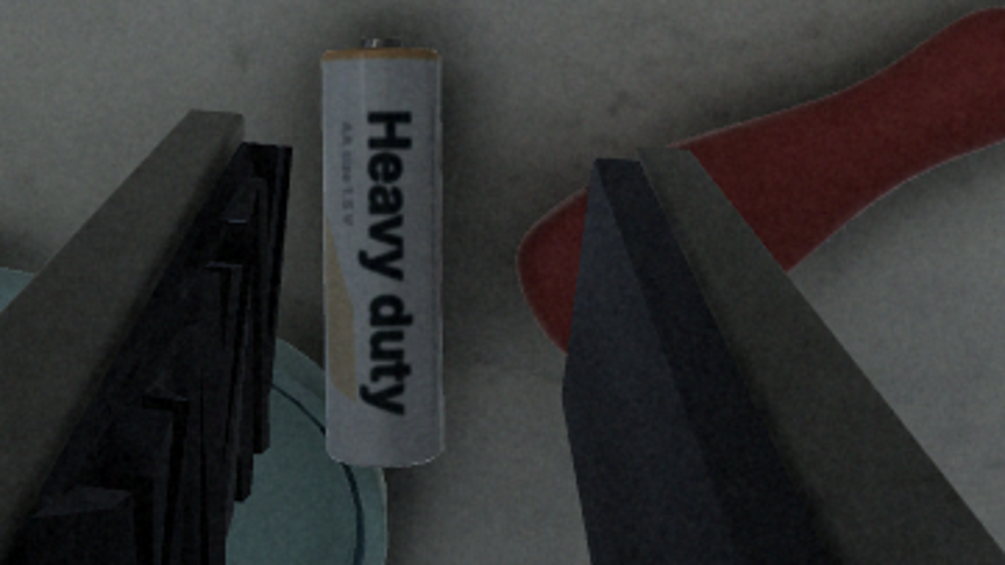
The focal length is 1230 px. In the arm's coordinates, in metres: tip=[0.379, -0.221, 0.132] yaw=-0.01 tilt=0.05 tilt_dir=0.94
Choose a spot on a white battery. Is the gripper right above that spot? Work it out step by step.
White battery: at (402, 313)
Going straight down, the gripper lands at: (417, 92)
Error right in the picture ≈ 0.000 m
Error up in the picture ≈ -0.025 m
Picture right, in the arm's axes = (cos(yaw), sin(yaw)) = (cos(-0.01), sin(-0.01)) = (1.000, -0.010)
Picture up, in the arm's axes = (-sin(yaw), cos(yaw)) = (0.010, 1.000)
Move = error right × picture right + error up × picture up = 0.000 × (1.000, -0.010) + (-0.025) × (0.010, 1.000) = (0.000, -0.025) m
Goal = tip + move = (0.379, -0.221) + (0.000, -0.025) = (0.379, -0.246) m
Length of the move = √(0.000² + (-0.025)²) = 0.025 m
Lined up (within 0.02 m)? 0.025 ≥ 0.02, so no
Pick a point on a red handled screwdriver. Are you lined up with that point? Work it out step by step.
Red handled screwdriver: at (839, 154)
Going straight down, the gripper lands at: (417, 92)
Error right in the picture ≈ 0.049 m
Error up in the picture ≈ -0.004 m
Picture right, in the arm's axes = (cos(yaw), sin(yaw)) = (cos(-0.01), sin(-0.01)) = (1.000, -0.010)
Picture up, in the arm's axes = (-sin(yaw), cos(yaw)) = (0.010, 1.000)
Move = error right × picture right + error up × picture up = 0.049 × (1.000, -0.010) + (-0.004) × (0.010, 1.000) = (0.049, -0.004) m
Goal = tip + move = (0.379, -0.221) + (0.049, -0.004) = (0.428, -0.225) m
Length of the move = √(0.049² + (-0.004)²) = 0.049 m
Lined up (within 0.02 m)? 0.049 ≥ 0.02, so no
